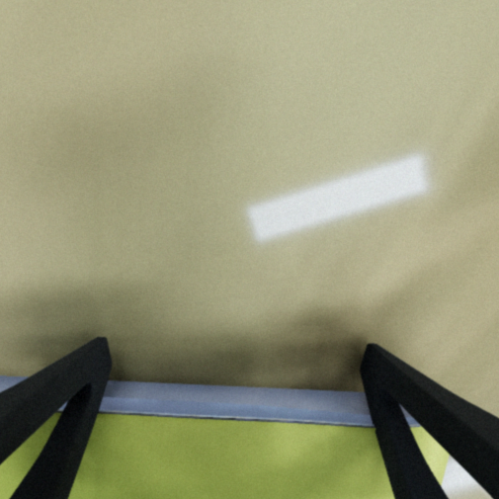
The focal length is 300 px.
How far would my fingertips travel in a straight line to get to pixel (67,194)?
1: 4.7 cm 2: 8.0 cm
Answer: 2
